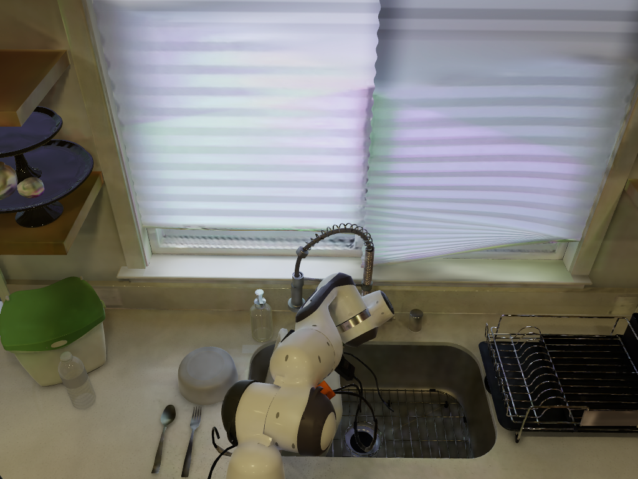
Q1. I need to know which of the dish rack at [559, 366] and the point at [86, 15] is farther from the camera.
A1. The dish rack at [559, 366]

Q2. I need to know which of the clear water bottle at [79, 395] and the point at [346, 382] is farther from the camera.
A2. The point at [346, 382]

Q3. I need to know which of the bowl at [217, 372] and the wire grid at [389, 403] is farther from the camera.
A3. The wire grid

